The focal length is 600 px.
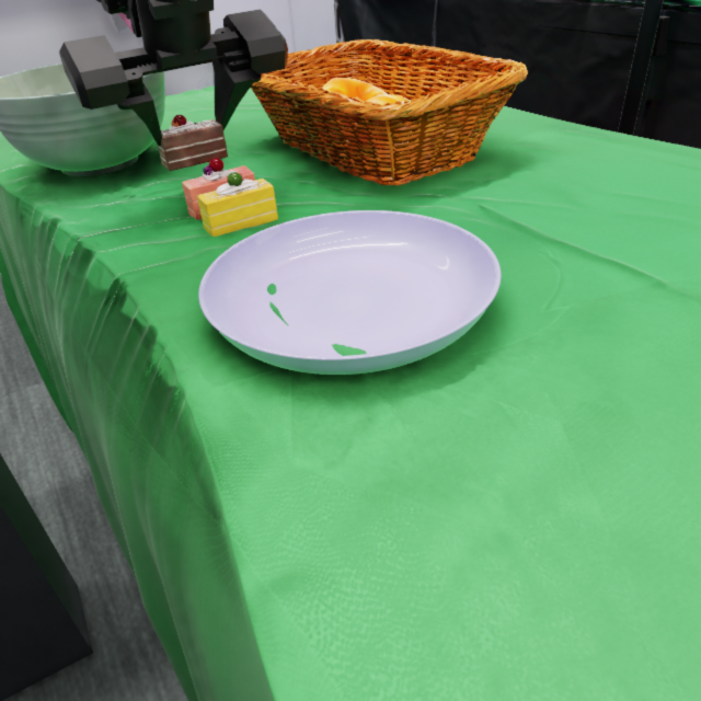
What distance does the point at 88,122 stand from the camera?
0.612 metres

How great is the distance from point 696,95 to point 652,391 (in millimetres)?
764

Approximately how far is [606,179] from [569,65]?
22.63 inches

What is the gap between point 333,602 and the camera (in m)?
0.236

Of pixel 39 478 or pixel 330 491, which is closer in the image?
pixel 330 491

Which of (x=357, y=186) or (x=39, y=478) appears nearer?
(x=357, y=186)

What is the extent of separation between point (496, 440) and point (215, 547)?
14.6cm

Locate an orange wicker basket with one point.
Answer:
(402,142)

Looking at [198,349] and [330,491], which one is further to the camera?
[198,349]

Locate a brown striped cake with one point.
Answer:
[175,152]

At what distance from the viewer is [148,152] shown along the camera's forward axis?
74.3 centimetres

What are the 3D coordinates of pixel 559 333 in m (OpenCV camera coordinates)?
(0.129, -0.011, 0.372)

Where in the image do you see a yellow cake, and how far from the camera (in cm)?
(228, 202), 51.3 cm

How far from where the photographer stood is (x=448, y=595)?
234 millimetres

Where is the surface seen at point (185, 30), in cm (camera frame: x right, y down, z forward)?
(-13.2, -25.7, 48.2)

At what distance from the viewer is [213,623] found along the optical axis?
0.292 meters

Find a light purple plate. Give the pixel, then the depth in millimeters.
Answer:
(413,261), 455 millimeters

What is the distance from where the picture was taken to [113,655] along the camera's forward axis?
951 mm

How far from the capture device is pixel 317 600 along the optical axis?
236 millimetres

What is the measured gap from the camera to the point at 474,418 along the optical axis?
315mm

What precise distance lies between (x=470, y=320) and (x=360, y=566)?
15.5cm
